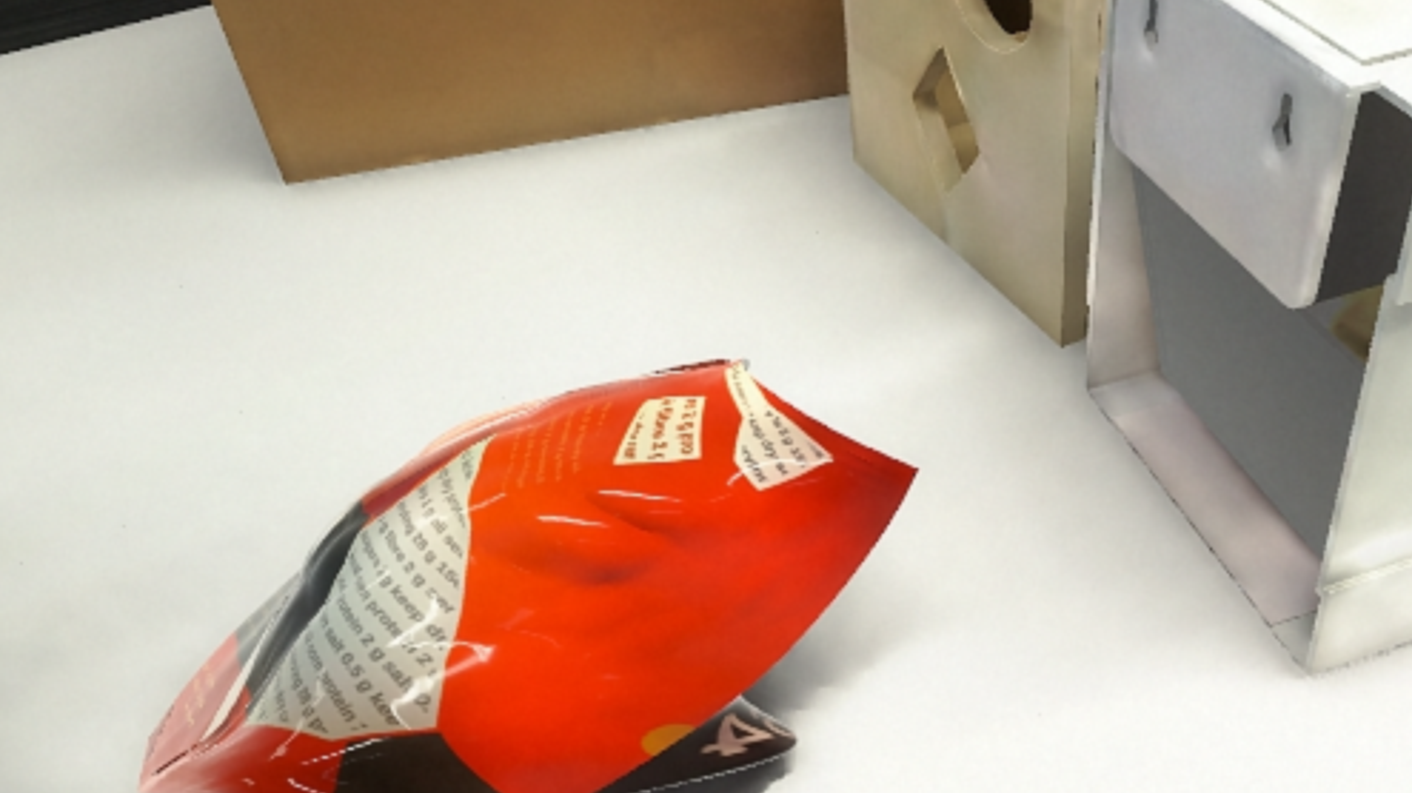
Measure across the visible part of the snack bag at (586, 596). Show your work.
Real span ~ 16.1 cm
Endpoints: (180, 693), (889, 524)
Span in pixels = sqrt((889 - 180)**2 + (693 - 524)**2) = 729 px
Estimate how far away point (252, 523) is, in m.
0.361
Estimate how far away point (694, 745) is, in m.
0.257
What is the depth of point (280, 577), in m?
0.343
